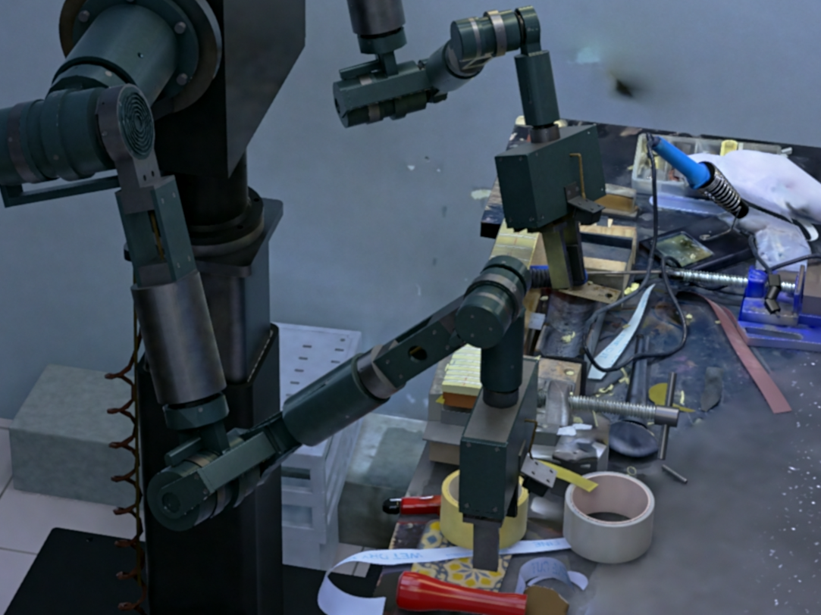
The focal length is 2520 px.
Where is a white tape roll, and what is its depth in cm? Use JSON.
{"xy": [628, 504], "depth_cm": 265.7}
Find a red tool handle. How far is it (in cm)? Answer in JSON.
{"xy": [426, 588], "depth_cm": 250.9}
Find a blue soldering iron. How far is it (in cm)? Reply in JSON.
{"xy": [683, 163], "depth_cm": 299.9}
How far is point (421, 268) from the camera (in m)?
3.847
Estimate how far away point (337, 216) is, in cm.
383.3
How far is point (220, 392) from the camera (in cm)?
239.4
